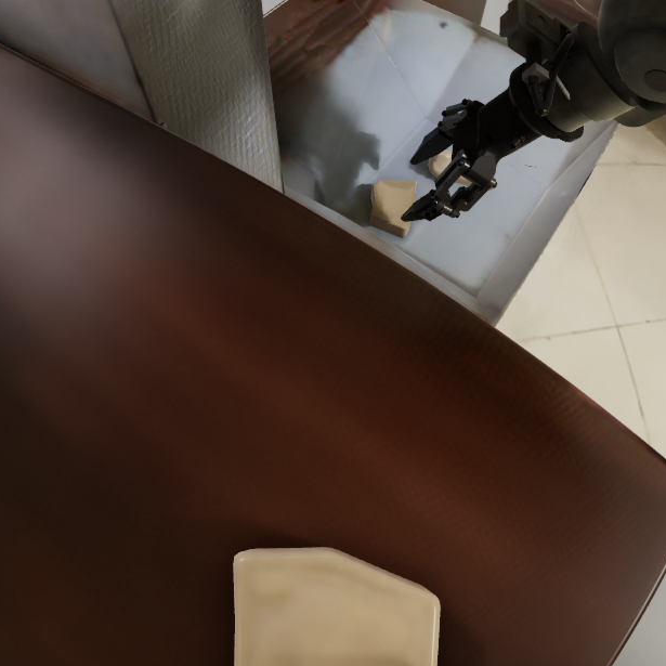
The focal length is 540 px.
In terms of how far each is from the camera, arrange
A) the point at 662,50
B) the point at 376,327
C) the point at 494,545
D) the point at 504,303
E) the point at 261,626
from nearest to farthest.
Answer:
1. the point at 261,626
2. the point at 494,545
3. the point at 376,327
4. the point at 662,50
5. the point at 504,303

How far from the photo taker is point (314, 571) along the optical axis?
11.9 centimetres

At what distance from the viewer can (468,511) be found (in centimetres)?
14.5

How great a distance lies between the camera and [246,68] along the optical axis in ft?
0.938

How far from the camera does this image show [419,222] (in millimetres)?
581

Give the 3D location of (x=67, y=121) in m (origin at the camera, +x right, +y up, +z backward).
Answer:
(-0.114, 0.093, -0.201)

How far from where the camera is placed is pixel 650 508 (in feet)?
0.469

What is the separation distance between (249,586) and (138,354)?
82mm

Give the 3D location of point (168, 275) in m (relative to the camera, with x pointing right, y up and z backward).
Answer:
(-0.055, 0.020, -0.173)

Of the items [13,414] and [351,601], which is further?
[13,414]

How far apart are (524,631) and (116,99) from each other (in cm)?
30.4

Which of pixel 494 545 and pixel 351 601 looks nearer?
pixel 351 601

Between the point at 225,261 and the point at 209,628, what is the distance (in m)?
0.115

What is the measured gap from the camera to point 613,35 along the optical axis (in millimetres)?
284

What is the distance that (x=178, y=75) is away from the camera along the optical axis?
24.5 cm

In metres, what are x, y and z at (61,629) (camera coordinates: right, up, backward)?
(-0.085, -0.089, -0.132)

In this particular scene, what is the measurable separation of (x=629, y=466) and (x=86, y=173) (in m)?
0.222

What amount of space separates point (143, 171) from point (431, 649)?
0.604ft

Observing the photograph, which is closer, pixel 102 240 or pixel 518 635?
pixel 518 635

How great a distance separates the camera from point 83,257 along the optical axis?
0.579 ft

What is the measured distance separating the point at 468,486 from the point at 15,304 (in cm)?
16.6

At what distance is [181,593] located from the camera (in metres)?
0.137

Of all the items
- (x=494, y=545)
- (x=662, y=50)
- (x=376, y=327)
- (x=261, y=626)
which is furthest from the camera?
(x=662, y=50)
